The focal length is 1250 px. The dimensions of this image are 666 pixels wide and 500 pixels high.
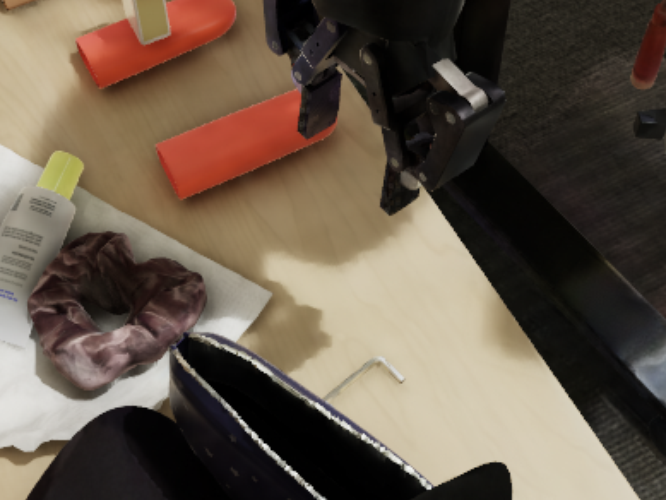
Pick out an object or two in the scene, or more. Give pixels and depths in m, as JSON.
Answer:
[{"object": "purple scrunchie", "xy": [95, 362], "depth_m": 0.694}, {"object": "white bottle", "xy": [17, 235], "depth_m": 0.738}, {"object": "dark blue zip pouch", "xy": [233, 425], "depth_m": 0.571}]

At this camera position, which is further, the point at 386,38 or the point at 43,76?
the point at 43,76

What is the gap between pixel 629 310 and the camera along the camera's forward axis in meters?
1.50

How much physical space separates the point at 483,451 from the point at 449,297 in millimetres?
98

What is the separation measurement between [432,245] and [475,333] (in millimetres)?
64

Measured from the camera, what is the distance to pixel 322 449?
27.07 inches

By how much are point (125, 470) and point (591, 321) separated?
94.8cm

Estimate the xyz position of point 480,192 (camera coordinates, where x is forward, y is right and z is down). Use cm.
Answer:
(158.9, 18.7, -7.3)

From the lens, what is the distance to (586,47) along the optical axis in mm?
1835

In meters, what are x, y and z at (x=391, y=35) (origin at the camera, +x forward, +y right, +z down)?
(0.526, 0.025, -0.091)

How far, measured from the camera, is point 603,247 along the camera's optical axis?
1.66 metres

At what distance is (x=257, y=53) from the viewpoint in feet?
2.76

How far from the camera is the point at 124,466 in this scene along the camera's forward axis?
0.64 m

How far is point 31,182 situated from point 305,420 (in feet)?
0.81

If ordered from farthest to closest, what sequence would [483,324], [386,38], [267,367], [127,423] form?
[483,324]
[127,423]
[267,367]
[386,38]

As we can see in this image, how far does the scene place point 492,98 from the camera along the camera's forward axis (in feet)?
1.78

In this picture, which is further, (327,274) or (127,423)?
(327,274)

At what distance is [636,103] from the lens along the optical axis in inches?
70.08
